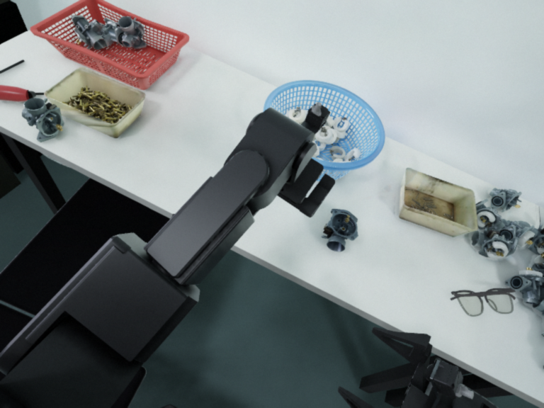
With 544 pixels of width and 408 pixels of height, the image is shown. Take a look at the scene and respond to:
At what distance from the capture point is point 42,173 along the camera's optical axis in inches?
41.20

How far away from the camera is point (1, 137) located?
1.305 m

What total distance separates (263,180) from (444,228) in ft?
1.853

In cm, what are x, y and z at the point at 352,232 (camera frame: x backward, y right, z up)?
(-64.9, 15.7, -5.6)

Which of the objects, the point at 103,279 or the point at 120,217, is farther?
the point at 120,217

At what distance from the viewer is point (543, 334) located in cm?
64.3

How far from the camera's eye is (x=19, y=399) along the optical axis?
27.0cm

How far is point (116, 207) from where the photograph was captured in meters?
1.003

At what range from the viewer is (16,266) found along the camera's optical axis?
0.856m

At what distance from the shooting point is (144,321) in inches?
12.17

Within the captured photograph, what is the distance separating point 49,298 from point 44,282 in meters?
0.047

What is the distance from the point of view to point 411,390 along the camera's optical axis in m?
0.411

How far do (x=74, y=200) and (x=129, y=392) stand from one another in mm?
563

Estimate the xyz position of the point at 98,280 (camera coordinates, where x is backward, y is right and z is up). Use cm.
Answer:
(-30.3, -15.9, -7.0)

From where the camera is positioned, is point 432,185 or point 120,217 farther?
point 120,217

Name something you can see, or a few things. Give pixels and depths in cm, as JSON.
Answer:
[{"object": "blue plastic basket", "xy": [362, 163], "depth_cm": 68.7}, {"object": "grey carburetor", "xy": [34, 111], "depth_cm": 63.4}, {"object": "eyeglasses", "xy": [468, 298], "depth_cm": 67.1}, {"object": "red plastic basket", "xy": [80, 49], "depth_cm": 76.0}]

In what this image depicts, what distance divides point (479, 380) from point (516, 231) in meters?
0.385

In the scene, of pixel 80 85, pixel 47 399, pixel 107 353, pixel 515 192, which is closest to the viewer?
pixel 47 399
